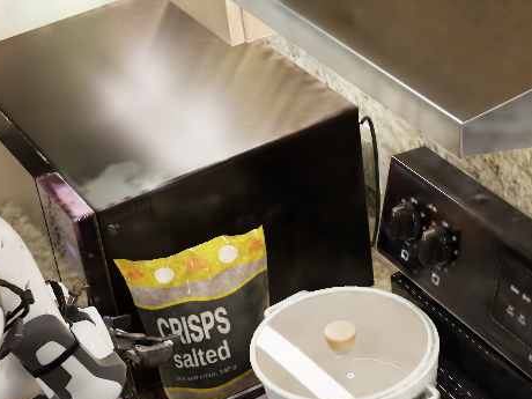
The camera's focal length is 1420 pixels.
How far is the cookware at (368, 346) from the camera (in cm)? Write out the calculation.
Actual size ≈ 24.7 cm
Edge pixels: (250, 346), (433, 346)
Size in pixels = 433 − 250 = 183 px
Distance = focal length × actual size / size in pixels = 1420 × 24.7 / 183 = 191.7 cm
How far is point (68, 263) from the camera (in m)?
2.06
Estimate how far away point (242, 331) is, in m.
2.05
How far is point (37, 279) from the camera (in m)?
1.53
